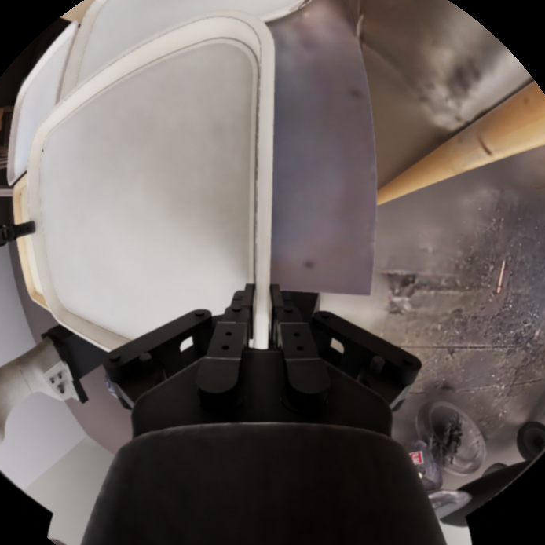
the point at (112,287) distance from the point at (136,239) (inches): 3.3
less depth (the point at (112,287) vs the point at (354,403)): point at (354,403)
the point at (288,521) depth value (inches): 0.6
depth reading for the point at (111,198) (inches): 7.6
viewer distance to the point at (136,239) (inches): 7.8
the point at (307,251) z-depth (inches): 8.1
